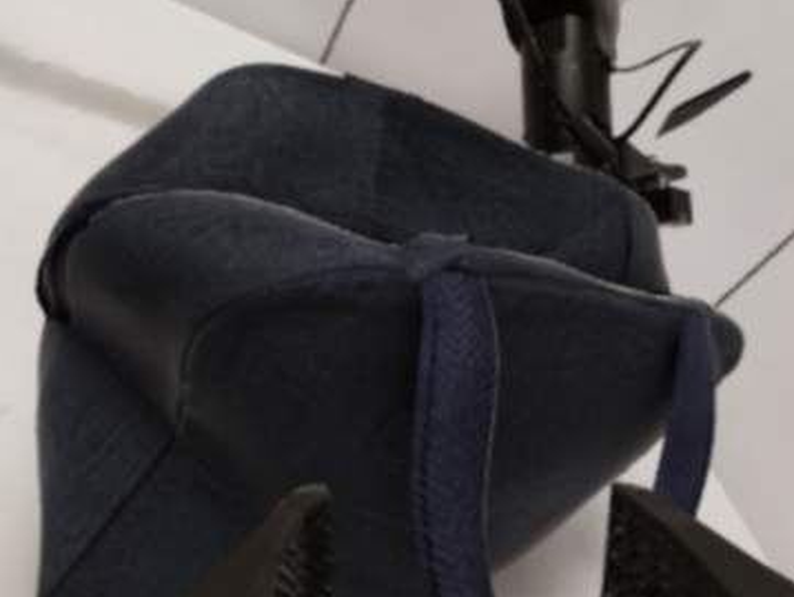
Query: The dark blue lunch bag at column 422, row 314: how do the jaws need to move on all three axes to get there? Tell me briefly.
Result: 0.8 cm left, 3.1 cm up and 3.9 cm forward.
